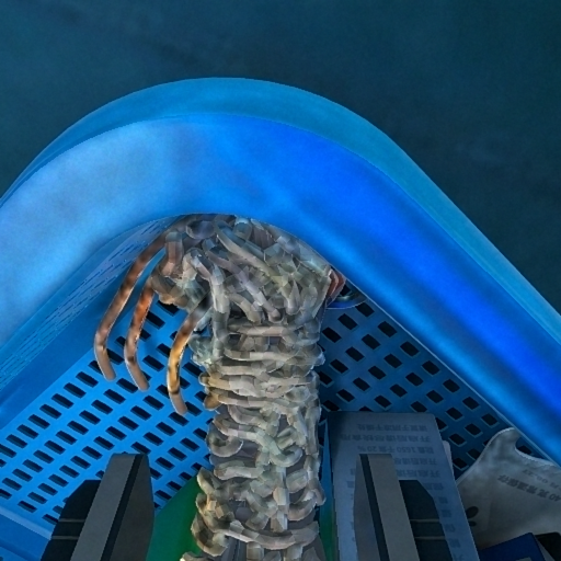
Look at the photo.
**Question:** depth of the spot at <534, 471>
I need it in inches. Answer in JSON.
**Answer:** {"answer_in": 8.8}

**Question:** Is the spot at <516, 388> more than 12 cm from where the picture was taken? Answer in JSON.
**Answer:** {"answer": false}

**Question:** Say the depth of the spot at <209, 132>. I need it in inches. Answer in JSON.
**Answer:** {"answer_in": 2.8}

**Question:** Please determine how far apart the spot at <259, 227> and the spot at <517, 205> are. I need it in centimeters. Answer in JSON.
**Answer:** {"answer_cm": 8.4}

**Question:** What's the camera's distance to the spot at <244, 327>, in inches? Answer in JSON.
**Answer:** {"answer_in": 6.7}

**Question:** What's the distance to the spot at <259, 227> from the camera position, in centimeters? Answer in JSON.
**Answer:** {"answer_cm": 15.8}

